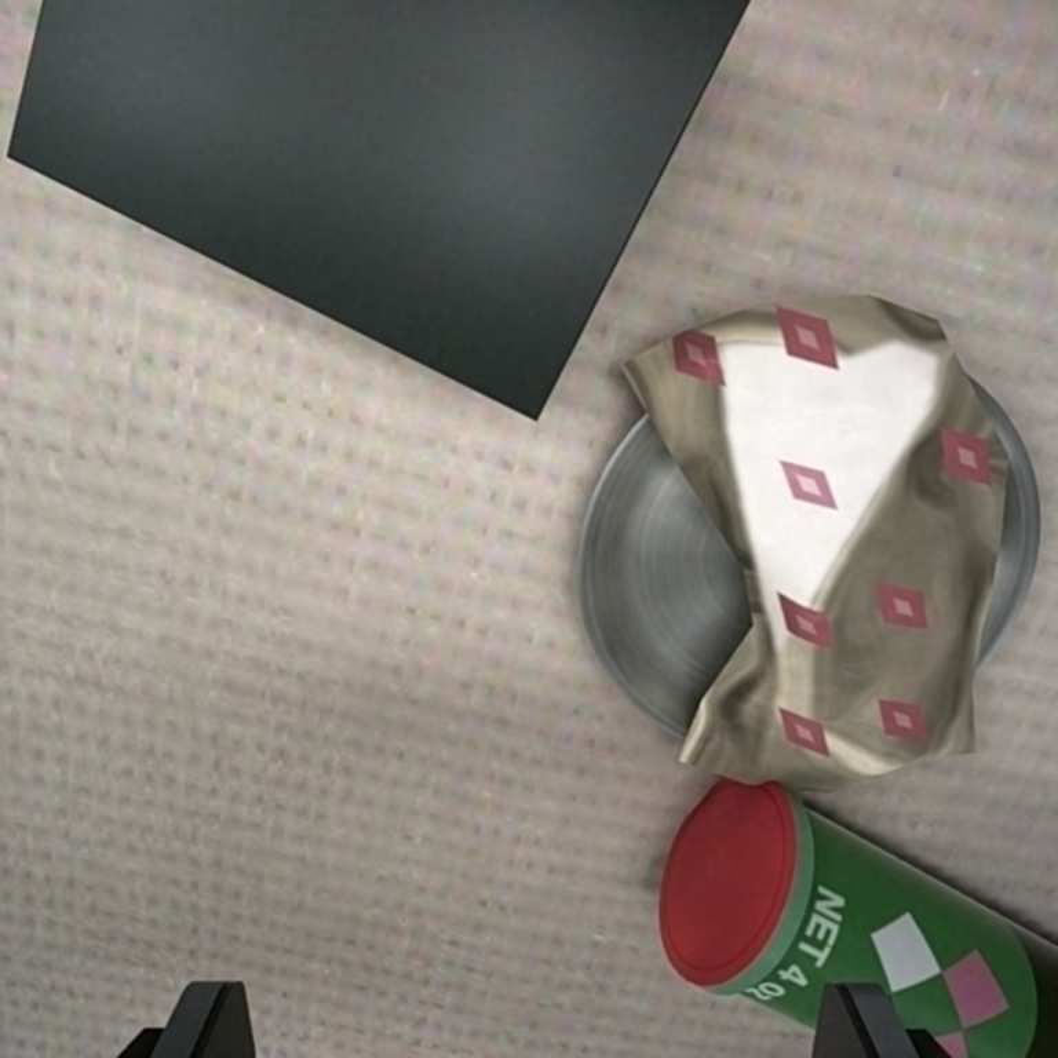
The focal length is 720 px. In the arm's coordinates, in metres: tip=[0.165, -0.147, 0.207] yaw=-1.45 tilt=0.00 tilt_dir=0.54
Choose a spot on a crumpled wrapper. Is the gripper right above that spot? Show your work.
Crumpled wrapper: pixel (774, 416)
Where the gripper would land: (531, 610)
Offset right in the picture ≈ 0.063 m
Offset up in the picture ≈ 0.073 m
Picture right, in the arm's axes = (cos(yaw), sin(yaw)) = (cos(-1.45), sin(-1.45)) = (0.121, -0.993)
Picture up, in the arm's axes = (-sin(yaw), cos(yaw)) = (0.993, 0.121)
Move = offset right * picture right + offset up * picture up = 0.063 * (0.121, -0.993) + 0.073 * (0.993, 0.121) = (0.080, -0.054) m
New position = tip + move = (0.165, -0.147) + (0.080, -0.054) = (0.245, -0.201) m
Distance to move = sqrt(0.080^2 + (-0.054)^2) = 0.097 m
Lined up (within 0.02 m)? 0.097 >= 0.02, so no
